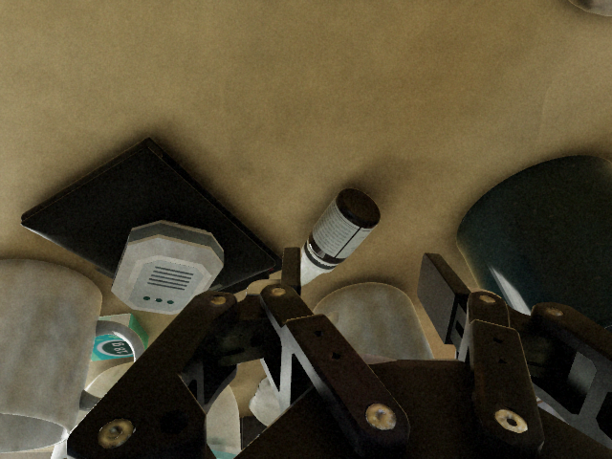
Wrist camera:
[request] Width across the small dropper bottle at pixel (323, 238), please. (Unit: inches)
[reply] 1.0
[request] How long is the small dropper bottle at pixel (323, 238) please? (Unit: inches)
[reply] 1.7
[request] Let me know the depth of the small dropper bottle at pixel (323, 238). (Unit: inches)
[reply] 7.9
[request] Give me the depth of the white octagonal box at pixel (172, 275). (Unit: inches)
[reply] 7.1
